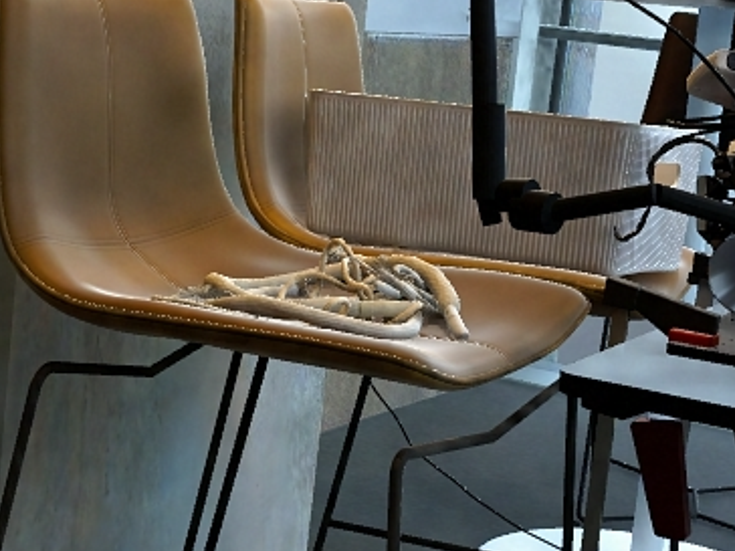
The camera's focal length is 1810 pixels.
- the frayed white cord at (390,273) z-depth: 6 feet.
- the thick white rope at (437,287) depth value: 6 feet.
- true distance the spot at pixel (57,263) to the spot at pixel (114,41): 1 foot.
